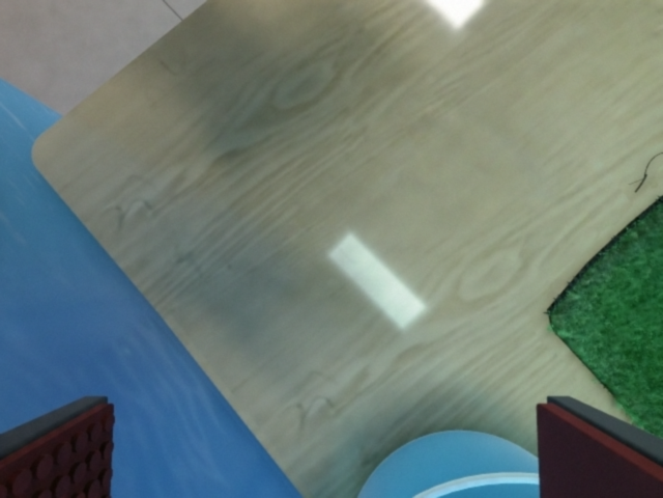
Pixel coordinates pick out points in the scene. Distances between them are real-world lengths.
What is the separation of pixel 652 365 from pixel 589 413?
0.910 ft

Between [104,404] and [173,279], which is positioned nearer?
[104,404]

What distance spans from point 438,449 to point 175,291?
0.716ft

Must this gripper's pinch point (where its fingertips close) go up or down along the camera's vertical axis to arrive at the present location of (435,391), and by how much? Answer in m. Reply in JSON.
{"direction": "down", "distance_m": 0.065}

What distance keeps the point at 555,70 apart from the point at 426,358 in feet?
0.82

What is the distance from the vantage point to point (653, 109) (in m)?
0.27

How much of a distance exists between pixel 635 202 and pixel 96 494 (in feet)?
1.17

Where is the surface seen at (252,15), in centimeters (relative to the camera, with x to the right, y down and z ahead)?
(-6.4, -18.9, 28.2)

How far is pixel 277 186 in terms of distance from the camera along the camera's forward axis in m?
0.27

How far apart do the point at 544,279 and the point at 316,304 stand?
6.92 inches

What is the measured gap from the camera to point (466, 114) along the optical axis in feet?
0.90

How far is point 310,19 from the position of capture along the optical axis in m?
0.28

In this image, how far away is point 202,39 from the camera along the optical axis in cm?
28.1

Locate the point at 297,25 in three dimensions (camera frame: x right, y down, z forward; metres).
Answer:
(-0.027, -0.180, 0.281)

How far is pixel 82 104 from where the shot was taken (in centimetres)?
27.9

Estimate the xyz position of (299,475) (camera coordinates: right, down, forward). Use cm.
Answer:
(-2.4, 17.0, 26.1)

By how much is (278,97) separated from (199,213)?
111mm

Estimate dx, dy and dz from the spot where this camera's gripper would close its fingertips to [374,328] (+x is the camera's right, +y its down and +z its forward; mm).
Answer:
(34, 18, 182)

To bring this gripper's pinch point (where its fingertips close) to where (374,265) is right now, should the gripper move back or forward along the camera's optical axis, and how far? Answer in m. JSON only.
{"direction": "forward", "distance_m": 0.184}

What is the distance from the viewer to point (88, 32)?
1067 millimetres

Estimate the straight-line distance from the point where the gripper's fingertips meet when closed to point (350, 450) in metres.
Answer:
0.21

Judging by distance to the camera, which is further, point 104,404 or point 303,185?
point 303,185

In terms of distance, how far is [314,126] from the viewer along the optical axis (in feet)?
0.91

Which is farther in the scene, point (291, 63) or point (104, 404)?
point (291, 63)

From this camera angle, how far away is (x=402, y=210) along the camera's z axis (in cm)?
27.1
